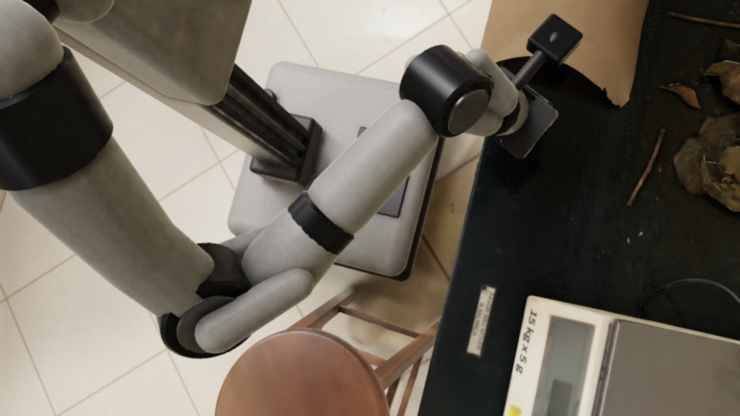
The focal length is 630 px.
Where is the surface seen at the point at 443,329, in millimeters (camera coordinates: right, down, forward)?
(92, 153, 795)

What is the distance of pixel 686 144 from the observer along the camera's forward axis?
0.77 meters

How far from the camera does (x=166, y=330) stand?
1.737ft

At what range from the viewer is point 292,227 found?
0.55m

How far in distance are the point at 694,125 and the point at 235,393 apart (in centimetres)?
78.3

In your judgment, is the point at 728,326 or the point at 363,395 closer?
the point at 728,326

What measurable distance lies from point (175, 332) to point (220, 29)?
1.286 feet

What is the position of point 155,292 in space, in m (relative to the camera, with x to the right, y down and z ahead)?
(-0.170, 0.067, 0.502)

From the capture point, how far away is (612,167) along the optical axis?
785mm

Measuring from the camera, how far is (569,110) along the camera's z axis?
2.640ft

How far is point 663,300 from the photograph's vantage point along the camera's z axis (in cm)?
75.1

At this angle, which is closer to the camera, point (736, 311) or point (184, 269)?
point (184, 269)

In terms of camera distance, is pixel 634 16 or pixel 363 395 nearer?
pixel 634 16

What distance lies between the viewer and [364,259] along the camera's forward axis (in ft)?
4.96

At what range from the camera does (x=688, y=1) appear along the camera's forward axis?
0.80 metres

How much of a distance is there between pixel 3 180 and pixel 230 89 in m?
0.69

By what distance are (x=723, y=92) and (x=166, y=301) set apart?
67.4 centimetres
